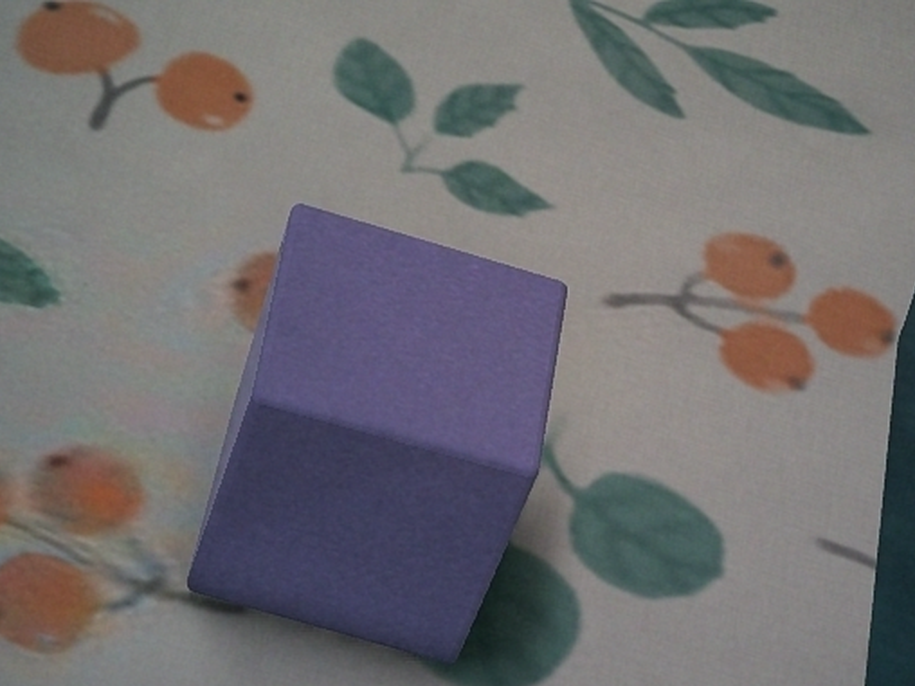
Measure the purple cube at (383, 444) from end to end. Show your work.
Real span ≈ 7.2 cm
Edge pixels: (329, 629), (442, 245)
Apparent span = √((442 - 329)² + (629 - 245)²) = 400 px
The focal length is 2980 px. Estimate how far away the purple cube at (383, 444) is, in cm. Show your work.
Depth = focal length × real span / apparent span = 2980 × 7.2 / 400 = 53.6 cm
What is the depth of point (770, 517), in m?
0.590
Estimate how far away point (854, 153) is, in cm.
68.7
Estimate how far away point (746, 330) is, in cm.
63.0
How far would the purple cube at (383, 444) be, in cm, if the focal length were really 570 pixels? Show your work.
Depth = focal length × real span / apparent span = 570 × 7.2 / 400 = 10.3 cm
